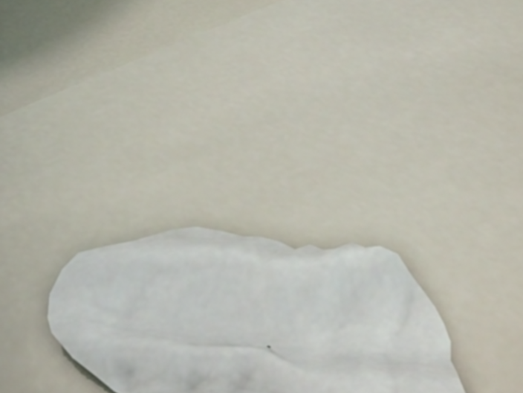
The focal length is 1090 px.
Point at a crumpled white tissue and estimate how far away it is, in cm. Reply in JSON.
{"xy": [352, 373], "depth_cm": 23.3}
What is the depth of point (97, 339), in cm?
24.2
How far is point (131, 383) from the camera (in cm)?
23.9
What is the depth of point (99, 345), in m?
0.241
